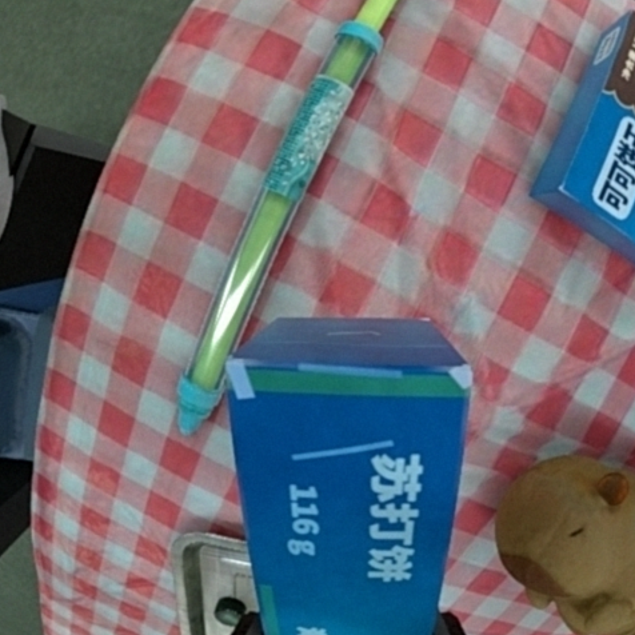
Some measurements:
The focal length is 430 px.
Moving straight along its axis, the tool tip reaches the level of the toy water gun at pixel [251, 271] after eleven centimetres.
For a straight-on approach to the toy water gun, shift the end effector six centimetres to the left and sixteen centimetres up.
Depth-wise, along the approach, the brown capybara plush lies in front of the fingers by eight centimetres.
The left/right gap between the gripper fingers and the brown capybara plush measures seventeen centimetres to the right.
